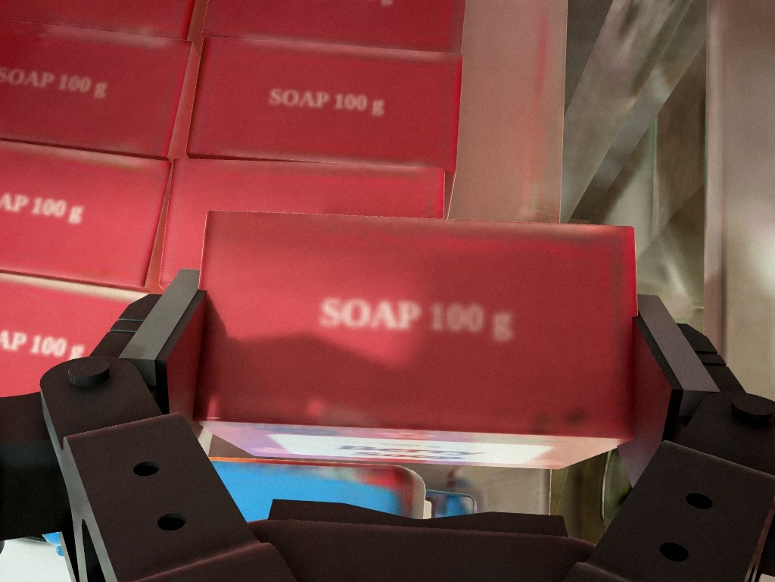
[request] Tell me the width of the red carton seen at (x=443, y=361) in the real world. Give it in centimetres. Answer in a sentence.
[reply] The physical width of the red carton seen at (x=443, y=361) comes out to 6.9 centimetres.
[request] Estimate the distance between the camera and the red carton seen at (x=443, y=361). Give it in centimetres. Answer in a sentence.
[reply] The range from the camera to the red carton seen at (x=443, y=361) is 13.6 centimetres.
